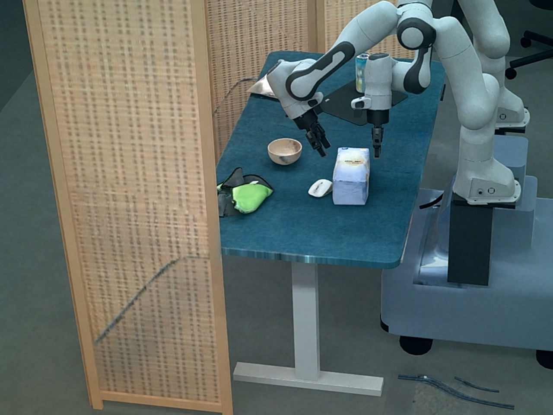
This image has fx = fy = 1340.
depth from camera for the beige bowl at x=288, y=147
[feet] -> Approximately 15.5 feet
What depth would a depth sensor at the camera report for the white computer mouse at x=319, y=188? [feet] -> Approximately 14.7 feet
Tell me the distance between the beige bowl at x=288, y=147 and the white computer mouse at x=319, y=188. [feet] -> Approximately 1.0 feet
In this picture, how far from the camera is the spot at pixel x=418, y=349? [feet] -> Approximately 16.0 feet
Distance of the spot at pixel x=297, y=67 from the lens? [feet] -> Approximately 14.1 feet
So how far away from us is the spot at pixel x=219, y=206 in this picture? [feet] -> Approximately 14.6 feet
